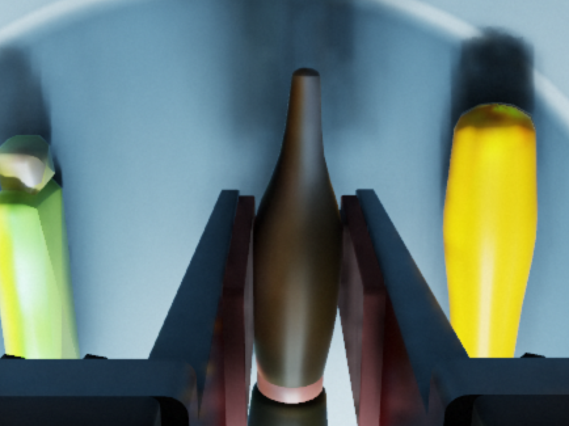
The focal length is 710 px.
Of the surface at 379,329 and the yellow handled screwdriver near 479,203, the lower depth value goes to the surface at 379,329.
The estimated depth of the yellow-green container near 32,270 from the camera is 145 mm.
Looking through the camera, the surface at 500,55 is about 150 mm away.
The depth at the surface at 171,5 is 148 mm.
The distance separating the surface at 399,418 and the yellow handled screwdriver near 479,203 is roughly 68 mm.
